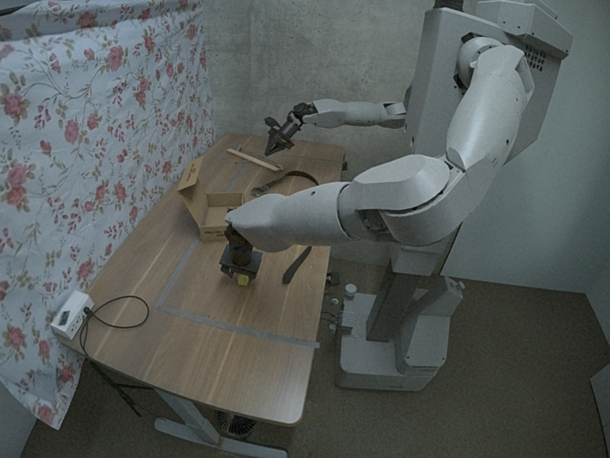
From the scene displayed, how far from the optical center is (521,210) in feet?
5.61

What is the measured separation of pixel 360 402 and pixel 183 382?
110.7 centimetres

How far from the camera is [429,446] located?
3.866ft

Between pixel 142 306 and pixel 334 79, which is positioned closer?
pixel 142 306

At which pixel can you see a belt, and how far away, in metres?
(263, 190), 1.253 metres

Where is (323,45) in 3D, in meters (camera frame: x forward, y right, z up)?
(1.377, 0.094, 0.951)

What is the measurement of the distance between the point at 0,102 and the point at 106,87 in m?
0.39

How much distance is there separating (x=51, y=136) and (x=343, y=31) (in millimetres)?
1368

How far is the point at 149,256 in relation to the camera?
91.9 centimetres

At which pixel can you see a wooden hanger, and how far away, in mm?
[261, 163], 1439 mm

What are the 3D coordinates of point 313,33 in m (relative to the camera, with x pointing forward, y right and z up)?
(1.346, 0.044, 1.005)

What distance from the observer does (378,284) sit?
2.06 metres

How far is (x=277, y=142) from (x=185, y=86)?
1.918 ft

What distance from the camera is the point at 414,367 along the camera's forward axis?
48.48 inches

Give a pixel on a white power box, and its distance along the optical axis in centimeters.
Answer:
[68,310], 65.3 centimeters

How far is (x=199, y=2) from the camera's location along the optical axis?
1131 mm

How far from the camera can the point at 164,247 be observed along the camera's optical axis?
959 millimetres

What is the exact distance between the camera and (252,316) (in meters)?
0.79

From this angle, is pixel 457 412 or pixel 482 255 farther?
pixel 482 255

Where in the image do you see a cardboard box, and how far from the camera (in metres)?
[202, 207], 1.038 metres

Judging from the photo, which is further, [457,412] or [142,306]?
[457,412]
